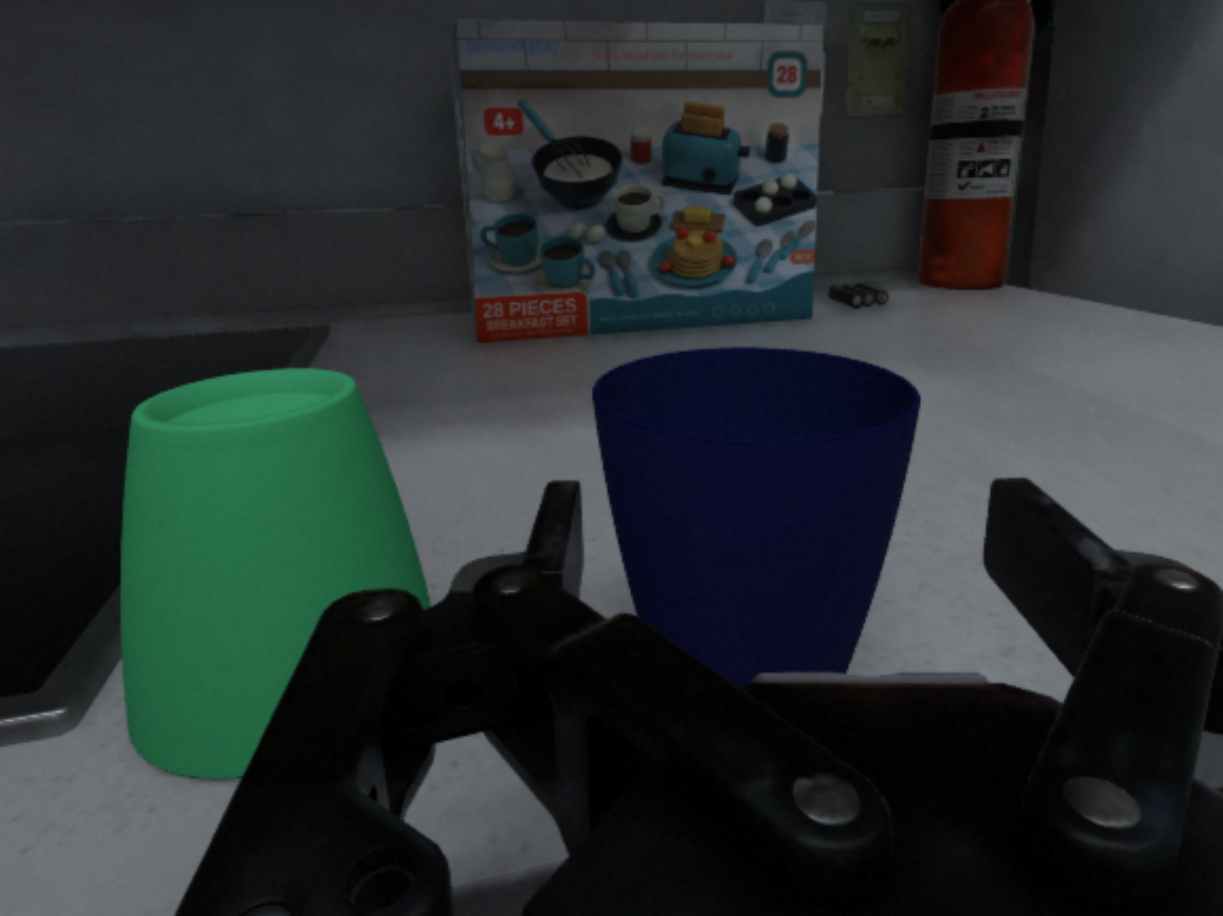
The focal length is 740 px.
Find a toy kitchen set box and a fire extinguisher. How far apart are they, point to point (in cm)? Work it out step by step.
Toy kitchen set box: at (595, 151), depth ≈ 56.9 cm
Fire extinguisher: at (965, 92), depth ≈ 71.9 cm
Difference across the image ≈ 36.6 cm
Depth difference = 71.9 - 56.9 = 15.0 cm
Total distance = √(difference across the image² + depth difference²) = √(36.6² + 15.0²) = 39.6 cm
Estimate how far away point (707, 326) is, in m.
0.627
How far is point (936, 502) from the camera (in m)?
0.296
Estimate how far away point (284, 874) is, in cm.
6.7
